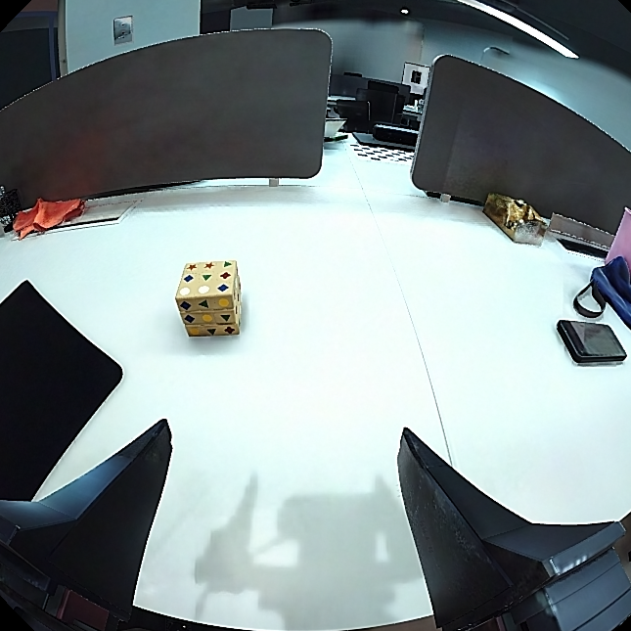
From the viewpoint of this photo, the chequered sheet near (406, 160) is 84.6cm away.
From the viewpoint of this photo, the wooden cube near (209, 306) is 27.2cm away.
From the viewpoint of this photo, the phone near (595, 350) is 29.5cm away.
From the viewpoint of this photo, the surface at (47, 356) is 25.3cm away.
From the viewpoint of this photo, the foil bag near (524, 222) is 49.8cm away.
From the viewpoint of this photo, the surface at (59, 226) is 48.8cm away.
